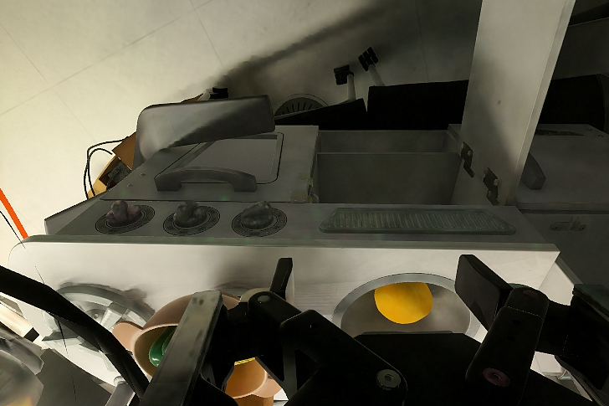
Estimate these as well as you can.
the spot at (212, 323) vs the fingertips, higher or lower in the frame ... Lower.
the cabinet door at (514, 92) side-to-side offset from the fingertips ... Right 17.8 centimeters.
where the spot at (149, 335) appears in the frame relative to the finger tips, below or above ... Below.
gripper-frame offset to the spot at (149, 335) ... Left 18.6 centimeters / down 11.2 centimeters / forward 7.8 centimeters.
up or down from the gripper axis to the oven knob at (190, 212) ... Down.
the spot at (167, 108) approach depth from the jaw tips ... 34.3 centimeters.
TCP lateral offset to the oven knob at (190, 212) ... Left 16.5 centimeters.
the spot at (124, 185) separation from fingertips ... 37.7 centimeters.
